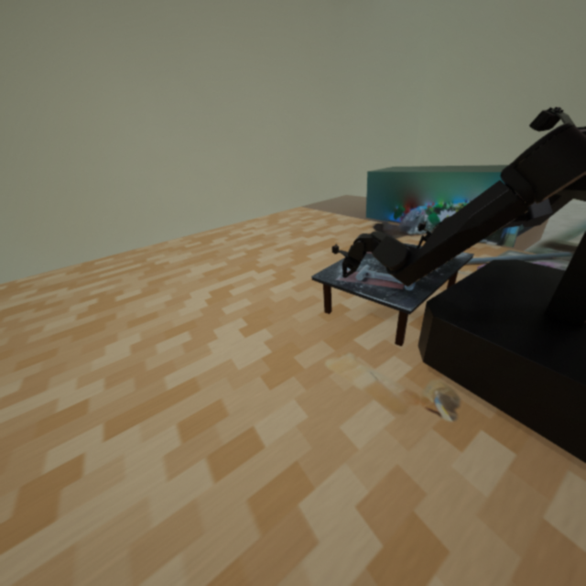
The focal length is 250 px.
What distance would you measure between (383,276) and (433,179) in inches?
57.96

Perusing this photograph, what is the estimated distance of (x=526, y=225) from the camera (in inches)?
42.24

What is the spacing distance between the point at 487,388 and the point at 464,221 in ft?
1.64

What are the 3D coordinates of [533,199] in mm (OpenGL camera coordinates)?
(532, 208, -552)

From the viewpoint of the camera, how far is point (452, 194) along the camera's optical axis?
6.351ft

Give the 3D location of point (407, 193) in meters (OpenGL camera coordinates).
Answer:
(1.030, 0.890, -2.235)

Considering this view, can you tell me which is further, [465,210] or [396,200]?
[396,200]

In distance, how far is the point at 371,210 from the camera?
2634 millimetres

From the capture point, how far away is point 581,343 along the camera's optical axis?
64.3 cm

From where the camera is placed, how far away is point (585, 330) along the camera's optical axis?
67.9cm

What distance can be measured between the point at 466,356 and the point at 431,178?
179.7 cm

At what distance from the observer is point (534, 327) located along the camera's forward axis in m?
0.71

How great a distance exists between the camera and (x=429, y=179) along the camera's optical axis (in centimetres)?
203.9

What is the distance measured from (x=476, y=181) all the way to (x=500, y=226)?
61.75 inches

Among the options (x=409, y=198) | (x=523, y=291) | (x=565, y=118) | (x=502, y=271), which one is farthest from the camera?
(x=409, y=198)

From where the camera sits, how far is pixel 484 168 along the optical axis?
185.2 cm

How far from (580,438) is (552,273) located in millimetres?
623

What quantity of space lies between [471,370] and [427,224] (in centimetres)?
165.8

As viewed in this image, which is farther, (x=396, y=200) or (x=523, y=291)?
(x=396, y=200)

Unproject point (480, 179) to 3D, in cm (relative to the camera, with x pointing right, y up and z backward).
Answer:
(132.0, 79.7, -175.8)

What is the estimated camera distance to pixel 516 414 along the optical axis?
2.269ft

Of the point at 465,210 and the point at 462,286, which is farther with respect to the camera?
the point at 462,286

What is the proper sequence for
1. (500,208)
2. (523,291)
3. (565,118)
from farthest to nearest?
(523,291) > (565,118) > (500,208)
